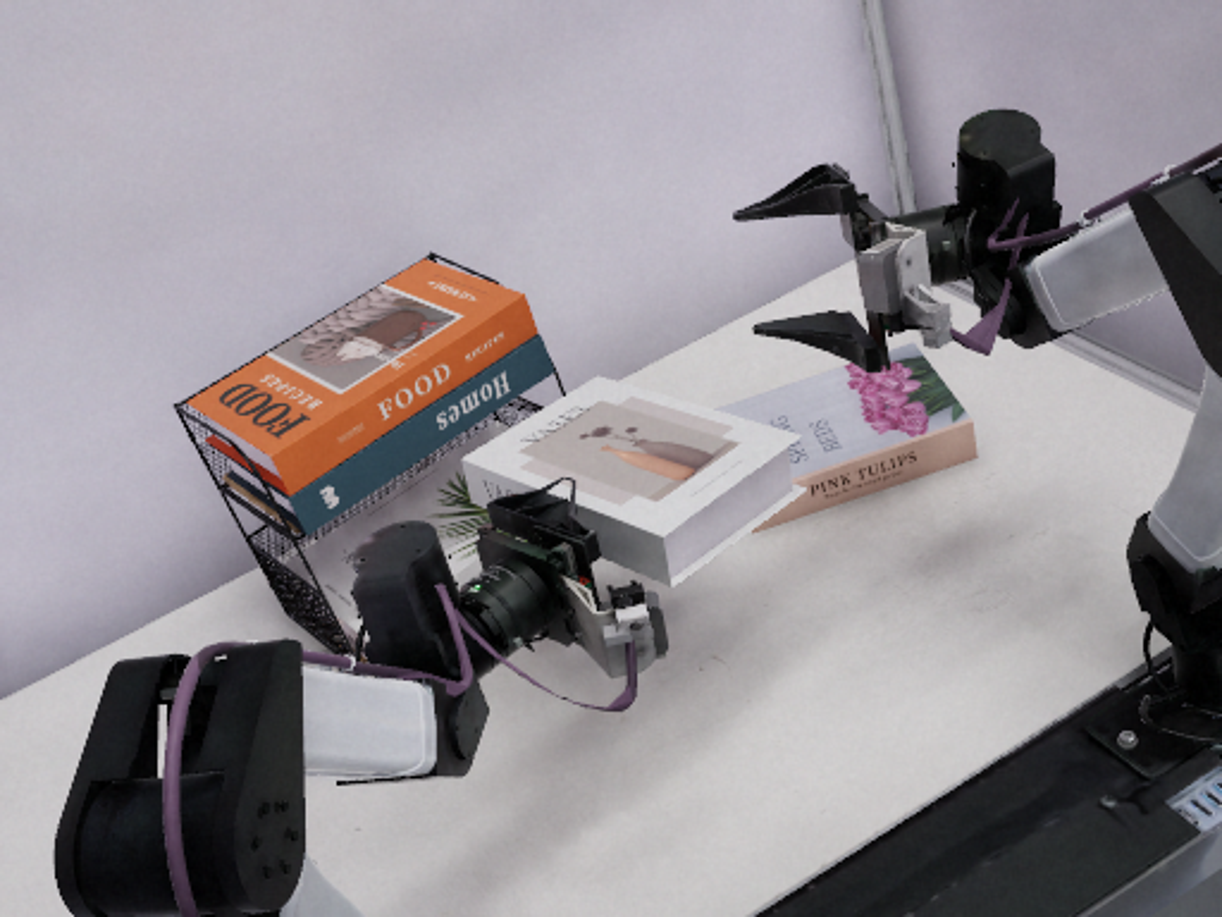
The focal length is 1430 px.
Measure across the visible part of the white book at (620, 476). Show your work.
Real span ≈ 23.3 cm
Endpoints: (492, 439), (765, 519)
Span in pixels = √((765 - 492)² + (519 - 439)²) = 284 px
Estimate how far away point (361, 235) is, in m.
1.46
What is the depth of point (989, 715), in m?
1.06
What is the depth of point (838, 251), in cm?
172.8
